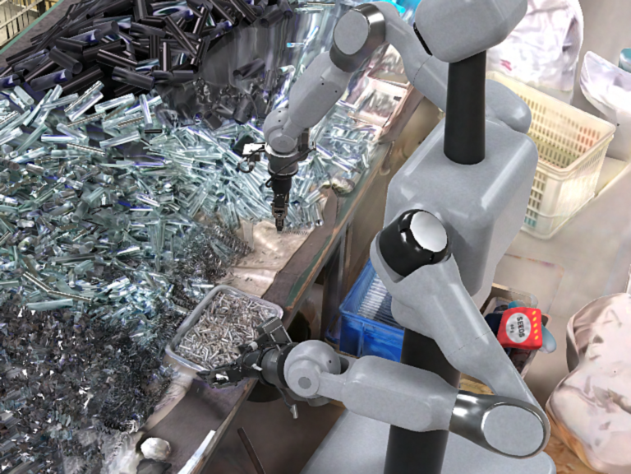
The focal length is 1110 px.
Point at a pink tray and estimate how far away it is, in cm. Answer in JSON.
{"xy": [373, 100], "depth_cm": 313.8}
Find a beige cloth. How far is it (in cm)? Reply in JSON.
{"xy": [263, 238], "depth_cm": 269.9}
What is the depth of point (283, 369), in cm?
190.5
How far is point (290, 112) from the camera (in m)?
2.41
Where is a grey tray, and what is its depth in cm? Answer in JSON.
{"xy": [196, 313], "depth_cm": 244.8}
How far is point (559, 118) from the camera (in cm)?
375.7
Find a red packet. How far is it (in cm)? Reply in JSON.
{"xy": [513, 327], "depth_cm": 282.5}
